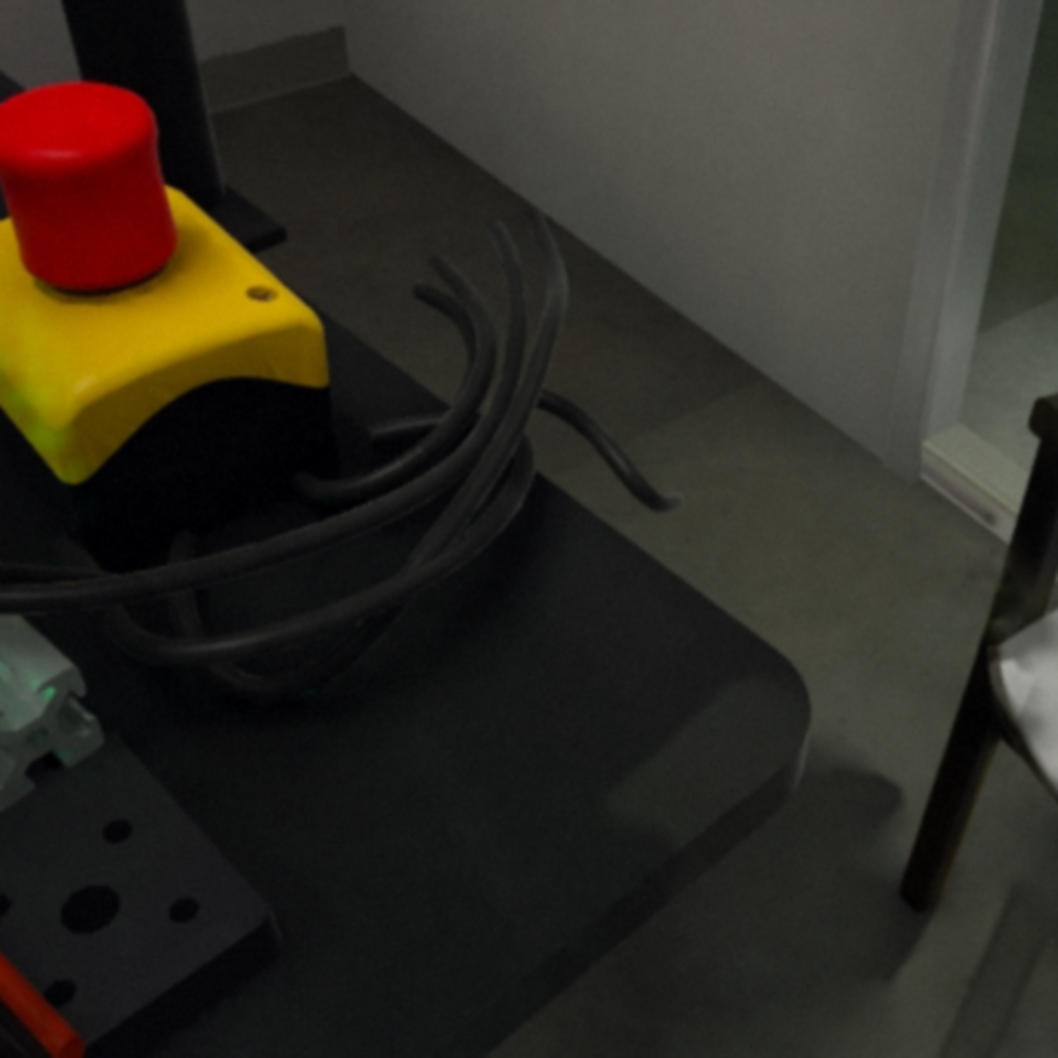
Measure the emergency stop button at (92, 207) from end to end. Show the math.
Real span ~ 4.9 cm
Endpoints: (51, 83), (118, 285)
Span in pixels = sqrt((118 - 51)**2 + (285 - 83)**2) = 213 px
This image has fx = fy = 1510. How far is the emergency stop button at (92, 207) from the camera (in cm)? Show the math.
Depth = focal length * real span / span in pixels = 1510 * 4.9 / 213 = 34.7 cm
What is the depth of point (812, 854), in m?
1.451
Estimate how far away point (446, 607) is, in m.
0.374
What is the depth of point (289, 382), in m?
0.377
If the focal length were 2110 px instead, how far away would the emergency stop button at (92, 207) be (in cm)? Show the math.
Depth = focal length * real span / span in pixels = 2110 * 4.9 / 213 = 48.5 cm
